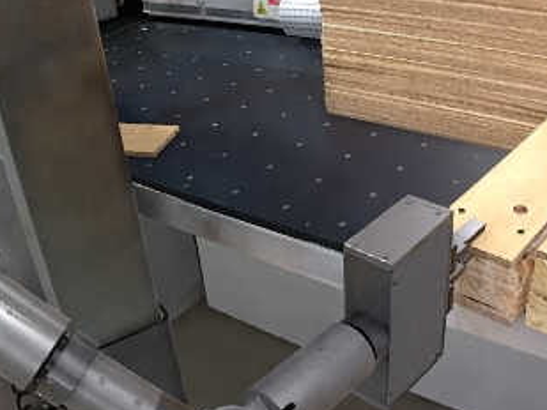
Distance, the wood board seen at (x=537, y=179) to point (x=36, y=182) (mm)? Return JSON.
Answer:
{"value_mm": 573}
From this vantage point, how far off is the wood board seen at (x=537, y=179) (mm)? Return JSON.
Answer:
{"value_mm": 679}
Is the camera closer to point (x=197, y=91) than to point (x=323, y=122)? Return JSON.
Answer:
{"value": false}
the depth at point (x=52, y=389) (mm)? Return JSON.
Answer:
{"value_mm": 431}
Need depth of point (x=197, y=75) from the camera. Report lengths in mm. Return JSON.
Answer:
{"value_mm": 1318}
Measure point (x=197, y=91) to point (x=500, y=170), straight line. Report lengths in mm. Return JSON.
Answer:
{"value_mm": 682}
